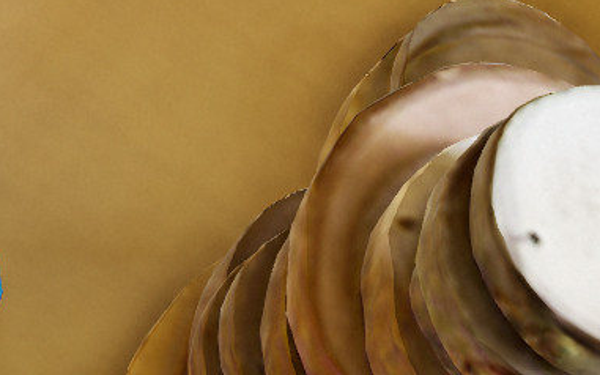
distance camera point (232, 136)
Measure in mm. Leave out the unit. 598
How far from the camera would you say point (455, 289) is? Measure in mm. Leave out the unit. 476
Let me know the depth of point (301, 363). Measure in mm. Leave out the unit. 514
